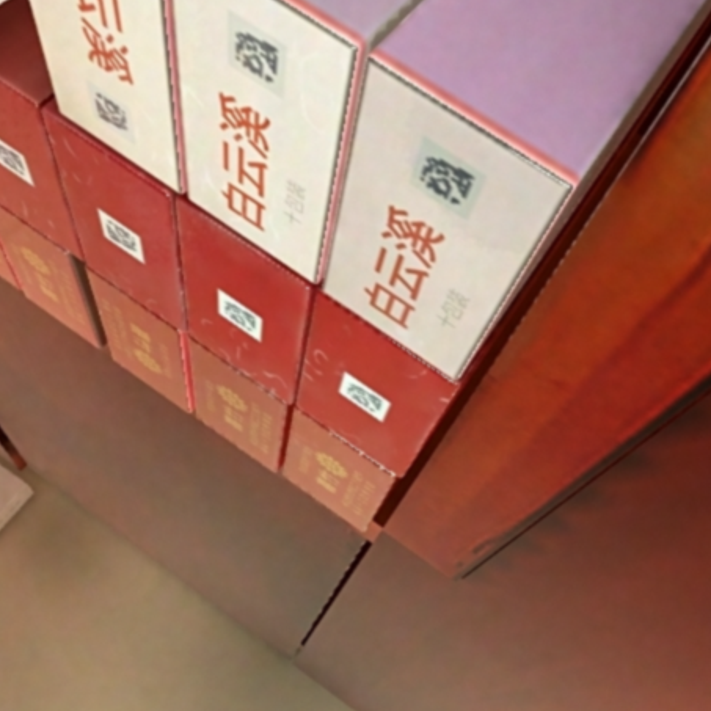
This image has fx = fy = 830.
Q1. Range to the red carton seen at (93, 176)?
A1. Approximately 258 millimeters.

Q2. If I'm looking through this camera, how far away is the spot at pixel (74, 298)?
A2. I'd say 370 millimeters.

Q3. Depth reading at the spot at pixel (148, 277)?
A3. The depth is 296 millimeters.

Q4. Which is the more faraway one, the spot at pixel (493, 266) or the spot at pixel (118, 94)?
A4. The spot at pixel (118, 94) is farther.

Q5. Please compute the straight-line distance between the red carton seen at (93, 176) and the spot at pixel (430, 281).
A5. Roughly 123 millimeters.

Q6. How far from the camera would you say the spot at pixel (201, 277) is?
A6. Looks like 270 millimeters.

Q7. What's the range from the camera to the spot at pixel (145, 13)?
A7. Close to 180 millimeters.

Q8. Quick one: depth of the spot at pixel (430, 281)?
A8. Around 194 millimeters.

